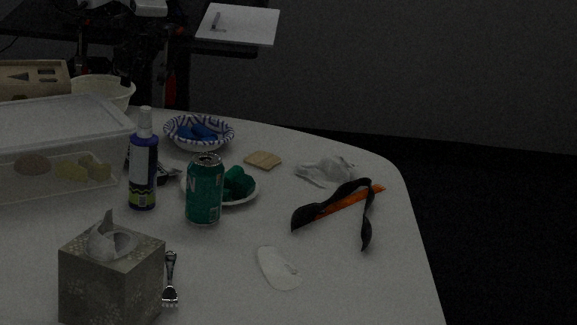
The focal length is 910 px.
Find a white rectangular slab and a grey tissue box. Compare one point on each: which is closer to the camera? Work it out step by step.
White rectangular slab: pixel (220, 16), depth ≈ 227.9 cm
Grey tissue box: pixel (110, 268), depth ≈ 125.2 cm
Depths: 125.2 < 227.9
Closer to the camera: grey tissue box
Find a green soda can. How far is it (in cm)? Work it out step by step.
Location: (197, 189)
Opposite edges: (202, 225), (206, 152)
Size in pixels = √((206 - 202)² + (225 - 152)²) = 73 px
True size ≈ 13.0 cm
Distance = focal length · true size / size in pixels = 910 · 13.0 / 73 = 162.1 cm
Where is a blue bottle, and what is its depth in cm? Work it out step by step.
Location: (146, 187)
Opposite edges: (129, 168), (156, 169)
Size in pixels = √((156 - 129)² + (169 - 168)²) = 27 px
True size ≈ 4.9 cm
Distance = focal length · true size / size in pixels = 910 · 4.9 / 27 = 165.1 cm
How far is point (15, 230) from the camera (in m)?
1.558
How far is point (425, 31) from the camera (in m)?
3.564
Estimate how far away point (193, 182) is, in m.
1.598
